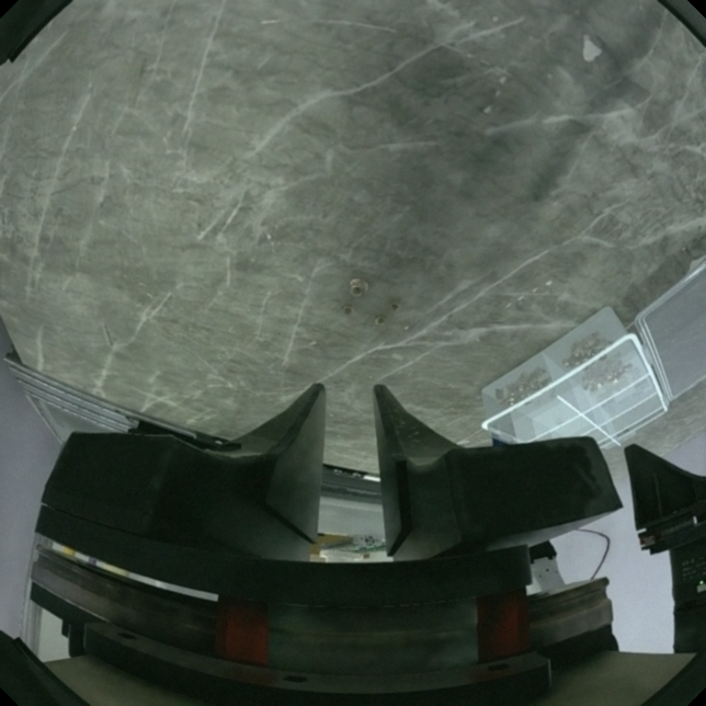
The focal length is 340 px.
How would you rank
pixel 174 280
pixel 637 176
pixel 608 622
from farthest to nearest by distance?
pixel 174 280 > pixel 637 176 > pixel 608 622

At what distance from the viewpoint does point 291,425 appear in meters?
0.09

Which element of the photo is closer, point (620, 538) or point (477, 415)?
point (477, 415)

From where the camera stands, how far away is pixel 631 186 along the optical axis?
0.12m

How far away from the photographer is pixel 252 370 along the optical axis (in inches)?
9.79

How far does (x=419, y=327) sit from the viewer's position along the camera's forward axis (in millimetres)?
211

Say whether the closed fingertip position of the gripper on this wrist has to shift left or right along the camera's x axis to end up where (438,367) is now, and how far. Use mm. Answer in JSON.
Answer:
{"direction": "right", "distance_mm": 65}

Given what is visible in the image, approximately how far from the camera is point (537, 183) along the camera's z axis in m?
0.13

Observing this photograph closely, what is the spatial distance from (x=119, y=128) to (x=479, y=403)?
32.2 centimetres

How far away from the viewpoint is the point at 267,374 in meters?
0.25

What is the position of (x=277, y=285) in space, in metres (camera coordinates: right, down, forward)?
(-0.043, -0.039, 0.186)

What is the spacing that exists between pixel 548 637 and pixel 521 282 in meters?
0.19

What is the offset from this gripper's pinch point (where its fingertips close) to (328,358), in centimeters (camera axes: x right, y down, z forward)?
(-1.6, -0.8, 9.4)

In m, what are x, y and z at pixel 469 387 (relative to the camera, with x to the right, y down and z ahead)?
(0.095, 0.028, 0.263)

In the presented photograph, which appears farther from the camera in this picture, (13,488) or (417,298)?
(13,488)

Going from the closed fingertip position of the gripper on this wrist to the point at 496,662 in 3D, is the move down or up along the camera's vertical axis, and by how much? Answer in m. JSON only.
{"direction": "down", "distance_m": 0.020}

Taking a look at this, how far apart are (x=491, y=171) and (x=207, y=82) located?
0.430 feet

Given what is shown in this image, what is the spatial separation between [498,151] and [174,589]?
1.309ft

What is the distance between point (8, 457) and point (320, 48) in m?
0.58

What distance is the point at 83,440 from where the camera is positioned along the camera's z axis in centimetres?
3.4

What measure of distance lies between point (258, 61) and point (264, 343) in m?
0.17

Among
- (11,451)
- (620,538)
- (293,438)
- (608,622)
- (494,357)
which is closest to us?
(608,622)

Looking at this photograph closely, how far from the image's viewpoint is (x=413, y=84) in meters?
0.10

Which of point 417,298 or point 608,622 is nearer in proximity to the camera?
point 608,622

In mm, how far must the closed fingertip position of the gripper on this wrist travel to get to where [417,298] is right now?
77

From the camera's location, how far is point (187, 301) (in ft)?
0.64

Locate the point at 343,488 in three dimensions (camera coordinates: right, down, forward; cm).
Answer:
(-1.4, 20.2, 47.0)
